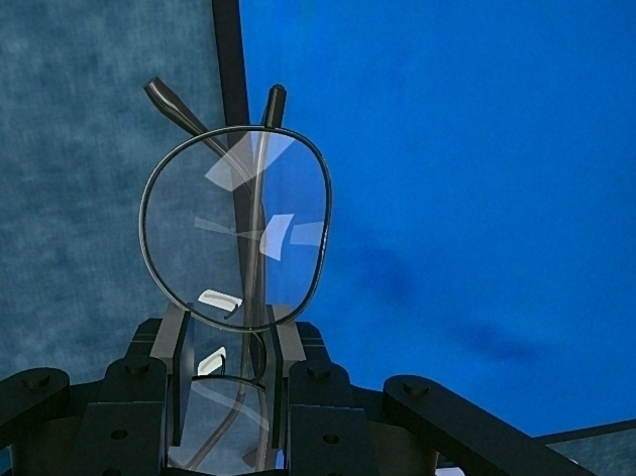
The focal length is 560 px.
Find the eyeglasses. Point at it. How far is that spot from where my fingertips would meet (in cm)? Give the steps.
Where the fingertips would meet: pixel (228, 345), depth ~ 15.1 cm
Eyeglasses: pixel (207, 231), depth ~ 13.6 cm
Ahead = object depth - fingertip depth = 13.6 - 15.1 = -1.5 cm
Right of the fingertips ~ -0.5 cm
Down from the fingertips ~ -3.0 cm
Distance = sqrt(ahead**2 + right**2 + down**2) = sqrt((-1.5)**2 + (-0.5)**2 + (-3.0)**2) = 3.4 cm
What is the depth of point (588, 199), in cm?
24.3
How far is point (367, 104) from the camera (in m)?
0.206
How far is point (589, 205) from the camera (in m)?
0.245
